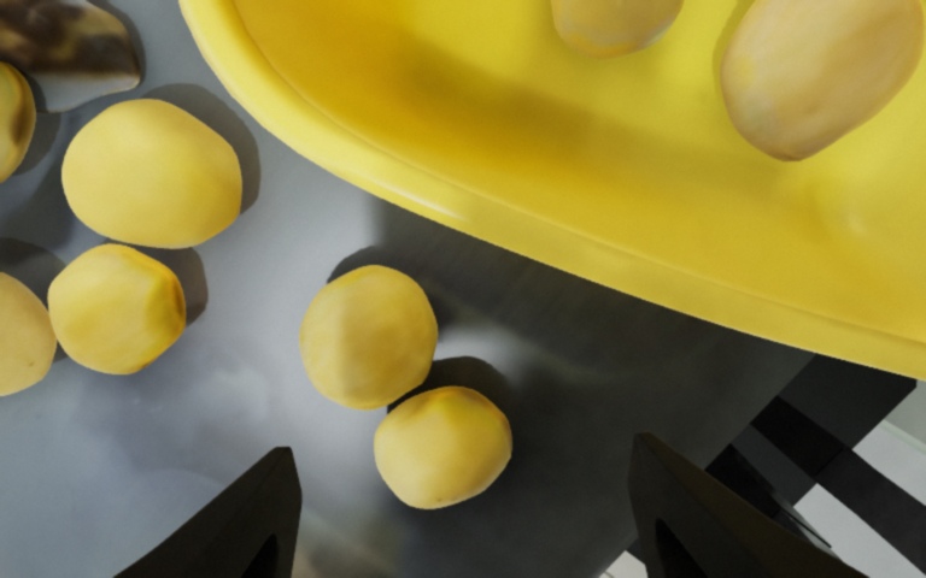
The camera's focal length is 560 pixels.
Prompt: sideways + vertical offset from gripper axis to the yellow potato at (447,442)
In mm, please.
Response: left: 4, down: 44

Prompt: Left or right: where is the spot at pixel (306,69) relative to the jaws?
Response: left

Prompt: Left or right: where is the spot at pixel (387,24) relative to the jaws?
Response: left

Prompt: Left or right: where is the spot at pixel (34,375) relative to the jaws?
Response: left

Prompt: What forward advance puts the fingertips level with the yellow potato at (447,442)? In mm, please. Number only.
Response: 52

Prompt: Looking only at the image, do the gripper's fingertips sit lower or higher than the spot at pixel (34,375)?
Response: lower

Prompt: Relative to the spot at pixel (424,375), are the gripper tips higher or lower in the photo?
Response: lower

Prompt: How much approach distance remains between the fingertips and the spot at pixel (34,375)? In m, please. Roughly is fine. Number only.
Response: 0.07

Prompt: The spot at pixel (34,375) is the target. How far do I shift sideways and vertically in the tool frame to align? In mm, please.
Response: left: 135, down: 29

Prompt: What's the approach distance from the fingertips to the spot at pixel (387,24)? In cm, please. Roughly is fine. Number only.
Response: 10

